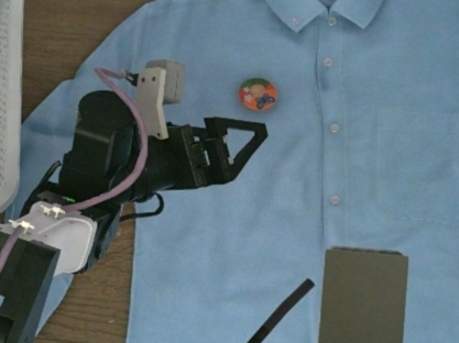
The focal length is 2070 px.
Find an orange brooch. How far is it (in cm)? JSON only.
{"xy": [252, 91], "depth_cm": 233.7}
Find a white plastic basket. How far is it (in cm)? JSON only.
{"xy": [0, 168], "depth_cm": 222.1}
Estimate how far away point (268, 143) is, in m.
2.317
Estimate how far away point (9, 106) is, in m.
2.217
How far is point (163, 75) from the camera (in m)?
2.061
